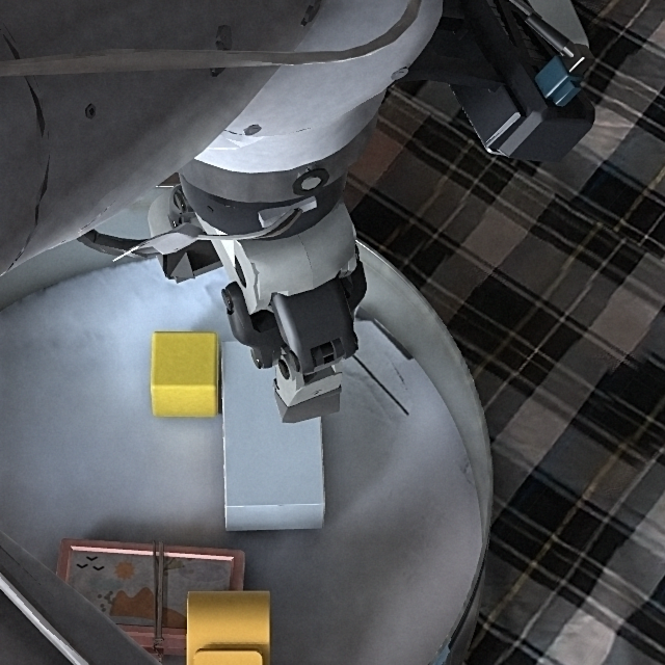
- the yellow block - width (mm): 27
